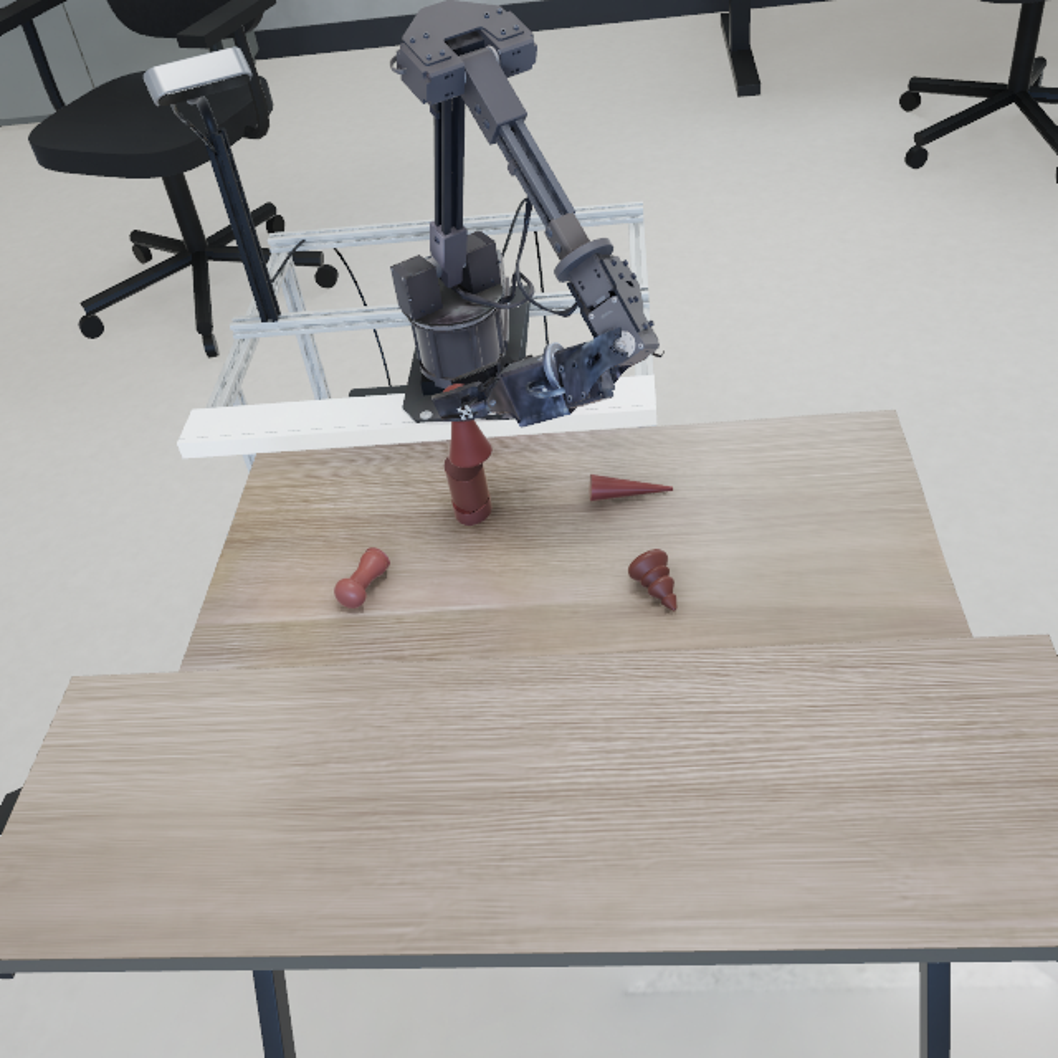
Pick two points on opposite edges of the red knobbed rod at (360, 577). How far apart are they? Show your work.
Actual size ≈ 6.0 cm
Opposite edges: (342, 604), (380, 549)
Size in the image = √((380 − 342)² + (604 − 549)²) = 67 px
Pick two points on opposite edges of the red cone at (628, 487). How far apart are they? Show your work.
Actual size ≈ 7.8 cm
Opposite edges: (588, 487), (672, 487)
Size in the image = 672 − 588 = 84 px
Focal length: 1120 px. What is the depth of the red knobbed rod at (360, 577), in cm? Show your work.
Distance from the camera = focal length × actual size ÷ size in the image = 1120 × 6.0 ÷ 67 = 100.3 cm
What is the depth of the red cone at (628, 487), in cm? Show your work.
Distance from the camera = focal length × actual size ÷ size in the image = 1120 × 7.8 ÷ 84 = 104.0 cm
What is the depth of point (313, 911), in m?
0.604
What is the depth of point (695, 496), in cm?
100.7
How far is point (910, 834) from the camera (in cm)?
59.8
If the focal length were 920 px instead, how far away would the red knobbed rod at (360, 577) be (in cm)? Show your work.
Distance from the camera = focal length × actual size ÷ size in the image = 920 × 6.0 ÷ 67 = 82.4 cm
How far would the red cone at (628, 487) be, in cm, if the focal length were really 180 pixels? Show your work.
Distance from the camera = focal length × actual size ÷ size in the image = 180 × 7.8 ÷ 84 = 16.7 cm
